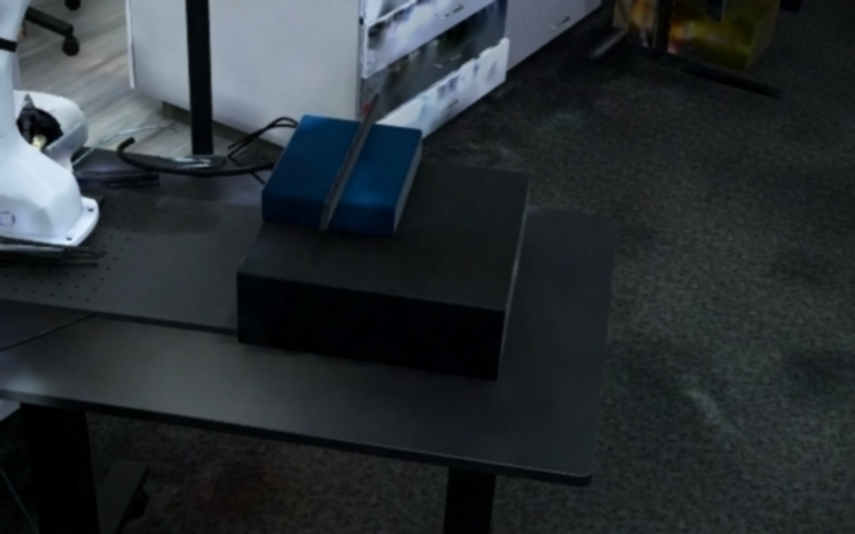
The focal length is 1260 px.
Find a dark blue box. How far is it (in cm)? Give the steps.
Location: (345, 176)
Edge pixels: (283, 151), (415, 172)
Apparent size = √((415 - 283)² + (172 - 151)²) = 134 px
Actual size ≈ 18.2 cm
Depth = focal length × actual size / apparent size = 1260 × 18.2 / 134 = 171.1 cm
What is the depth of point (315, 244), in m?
1.61
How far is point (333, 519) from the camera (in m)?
2.40
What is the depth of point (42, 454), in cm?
194.2
